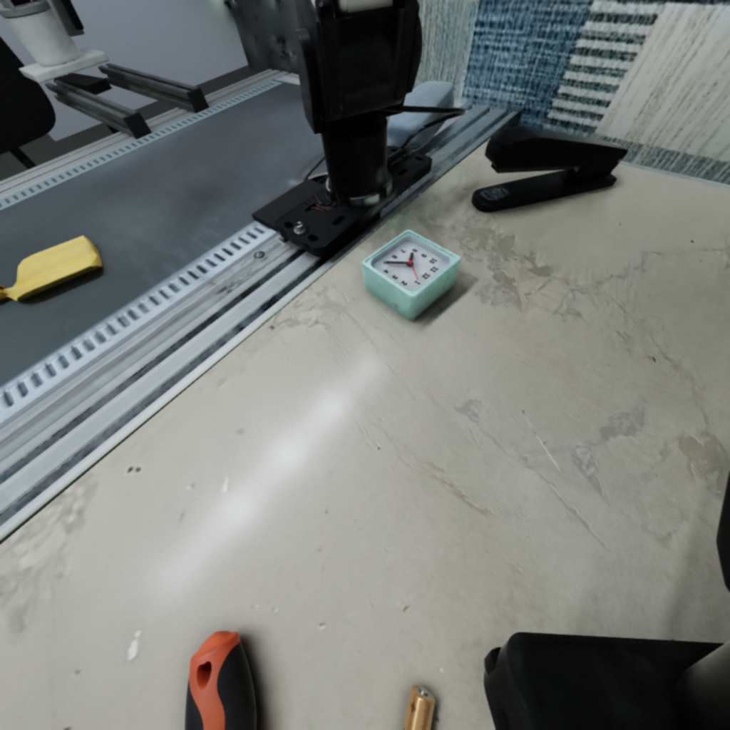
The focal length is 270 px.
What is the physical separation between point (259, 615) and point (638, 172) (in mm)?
530

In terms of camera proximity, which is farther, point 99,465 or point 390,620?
point 99,465

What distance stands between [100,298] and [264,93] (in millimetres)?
556

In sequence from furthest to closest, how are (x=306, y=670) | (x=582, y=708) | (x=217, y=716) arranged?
(x=306, y=670)
(x=217, y=716)
(x=582, y=708)

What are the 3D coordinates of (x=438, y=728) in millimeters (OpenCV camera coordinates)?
(32, 156, 115)

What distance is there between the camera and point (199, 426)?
193 mm

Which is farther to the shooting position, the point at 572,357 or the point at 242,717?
the point at 572,357

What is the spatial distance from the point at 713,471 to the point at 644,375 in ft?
0.206

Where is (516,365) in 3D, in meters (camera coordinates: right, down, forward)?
(0.111, 0.000, 0.197)

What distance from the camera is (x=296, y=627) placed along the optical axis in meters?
0.135

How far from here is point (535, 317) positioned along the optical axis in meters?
0.217

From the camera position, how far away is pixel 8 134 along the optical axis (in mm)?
1022

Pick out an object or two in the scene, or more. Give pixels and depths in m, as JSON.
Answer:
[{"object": "black stapler", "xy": [536, 154], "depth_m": 0.254}, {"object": "yellow scoop", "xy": [79, 262], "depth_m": 0.303}, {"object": "mint green alarm clock", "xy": [413, 279], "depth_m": 0.208}]

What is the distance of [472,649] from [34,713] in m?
0.209

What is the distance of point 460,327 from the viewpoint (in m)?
0.218

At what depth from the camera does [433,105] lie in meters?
0.353

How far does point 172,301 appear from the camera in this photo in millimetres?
262

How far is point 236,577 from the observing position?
0.147 meters
